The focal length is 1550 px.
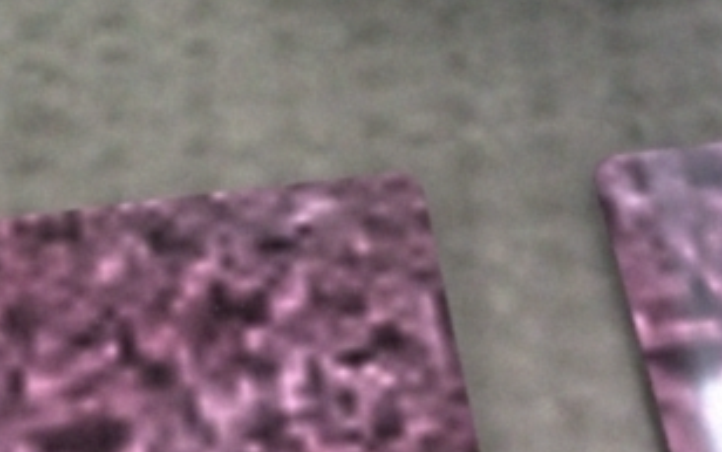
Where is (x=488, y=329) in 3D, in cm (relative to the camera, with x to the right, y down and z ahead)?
(1.6, 1.3, 19.3)

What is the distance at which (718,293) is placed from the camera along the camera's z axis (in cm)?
19.4

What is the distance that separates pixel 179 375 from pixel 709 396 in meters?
0.06

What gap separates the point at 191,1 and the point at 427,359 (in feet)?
0.21

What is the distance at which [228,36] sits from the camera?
21.4 centimetres

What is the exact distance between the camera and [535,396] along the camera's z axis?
0.618 feet

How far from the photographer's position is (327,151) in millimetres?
205

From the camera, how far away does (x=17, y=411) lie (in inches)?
7.14

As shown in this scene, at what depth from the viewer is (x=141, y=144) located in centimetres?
20.5

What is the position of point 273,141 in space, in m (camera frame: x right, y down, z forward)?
(-0.012, -0.011, 0.206)

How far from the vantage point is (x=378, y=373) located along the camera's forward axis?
186 millimetres

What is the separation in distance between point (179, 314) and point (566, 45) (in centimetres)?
6.7

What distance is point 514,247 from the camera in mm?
199

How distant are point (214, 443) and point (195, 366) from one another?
10 mm

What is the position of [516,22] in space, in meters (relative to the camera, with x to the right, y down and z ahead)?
(0.021, -0.028, 0.218)

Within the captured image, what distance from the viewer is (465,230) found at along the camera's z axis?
7.88 inches
